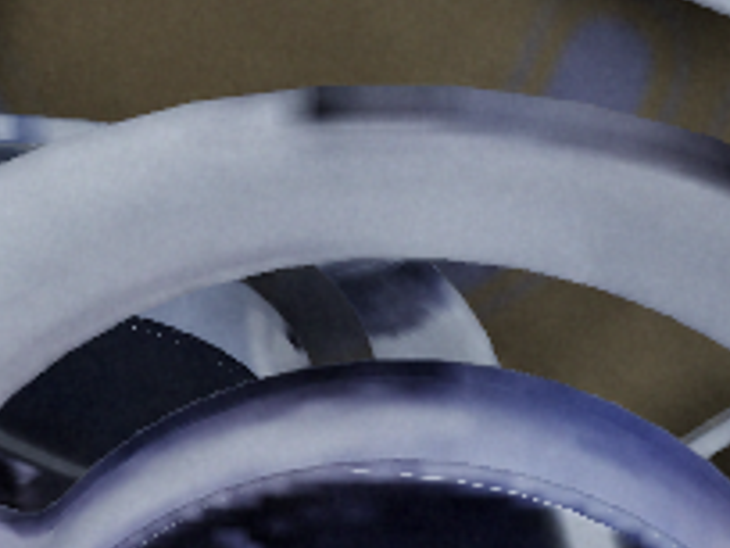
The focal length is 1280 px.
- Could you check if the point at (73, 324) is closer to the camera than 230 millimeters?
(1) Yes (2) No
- (1) Yes
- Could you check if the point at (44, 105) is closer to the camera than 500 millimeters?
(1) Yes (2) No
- (1) Yes
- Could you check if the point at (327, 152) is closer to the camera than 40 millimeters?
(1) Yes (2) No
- (2) No
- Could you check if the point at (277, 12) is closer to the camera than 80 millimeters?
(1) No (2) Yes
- (1) No
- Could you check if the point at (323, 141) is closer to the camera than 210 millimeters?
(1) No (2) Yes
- (2) Yes
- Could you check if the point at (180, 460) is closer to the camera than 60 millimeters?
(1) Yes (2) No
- (2) No
